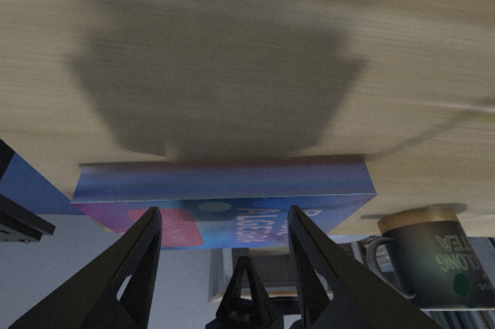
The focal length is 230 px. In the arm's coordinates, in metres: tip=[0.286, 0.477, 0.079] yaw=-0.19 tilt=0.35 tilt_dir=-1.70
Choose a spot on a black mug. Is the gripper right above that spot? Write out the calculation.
Black mug: at (425, 254)
Going straight down, the gripper lands at: (224, 154)
Gap right in the picture: about 0.212 m
Gap up in the picture: about -0.117 m
Picture right, in the arm's axes = (cos(yaw), sin(yaw)) = (cos(-0.19), sin(-0.19)) = (0.982, -0.189)
Picture up, in the arm's axes = (-sin(yaw), cos(yaw)) = (0.189, 0.982)
Move = gap right * picture right + gap up * picture up = 0.212 * (0.982, -0.189) + (-0.117) * (0.189, 0.982) = (0.186, -0.155) m
Target = tip + move = (0.286, 0.477) + (0.186, -0.155) = (0.472, 0.322) m
Length of the move = sqrt(0.186^2 + (-0.155)^2) = 0.242 m
Lined up (within 0.02 m)? 0.242 >= 0.02, so no
